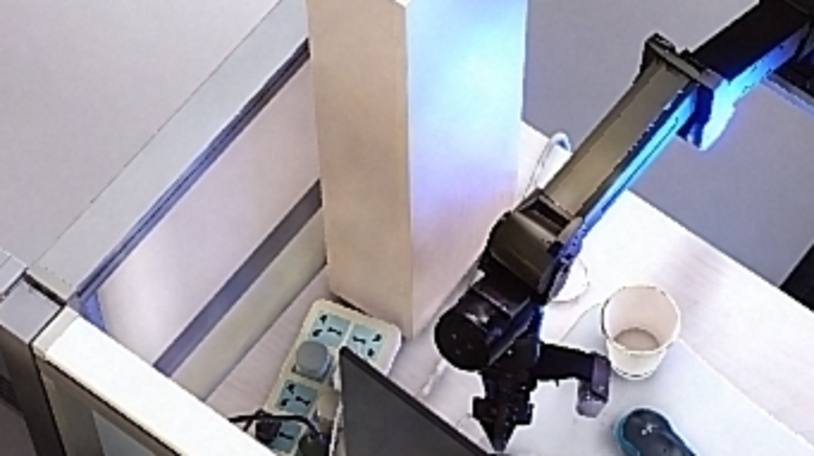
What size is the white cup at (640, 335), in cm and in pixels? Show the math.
Physical size ≈ 9.8 cm
Edges: (640, 284), (640, 379)
Size in the image = 379 − 284 = 95 px
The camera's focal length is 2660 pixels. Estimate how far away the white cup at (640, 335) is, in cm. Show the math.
Distance from the camera = focal length × physical size / size in the image = 2660 × 9.8 / 95 = 274.4 cm
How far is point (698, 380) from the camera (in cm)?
265.9
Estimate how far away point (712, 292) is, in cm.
276.7
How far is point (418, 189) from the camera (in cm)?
246.6
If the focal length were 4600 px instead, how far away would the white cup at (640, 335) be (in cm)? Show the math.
Distance from the camera = focal length × physical size / size in the image = 4600 × 9.8 / 95 = 474.5 cm
